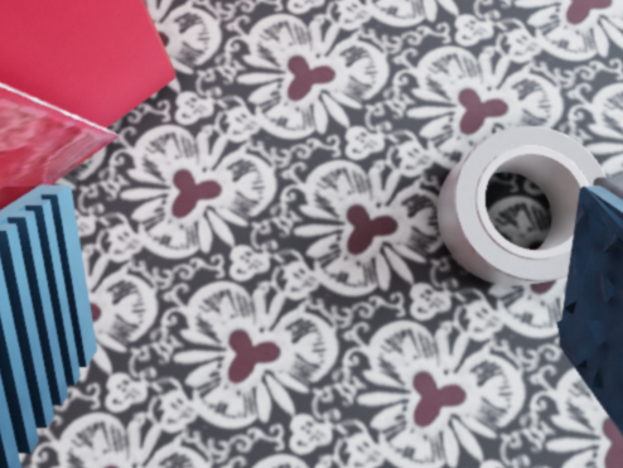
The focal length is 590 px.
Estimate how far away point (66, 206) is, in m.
0.07
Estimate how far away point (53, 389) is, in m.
0.07
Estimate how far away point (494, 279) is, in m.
0.15
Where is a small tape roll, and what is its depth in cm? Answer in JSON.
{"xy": [460, 236], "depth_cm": 14.7}
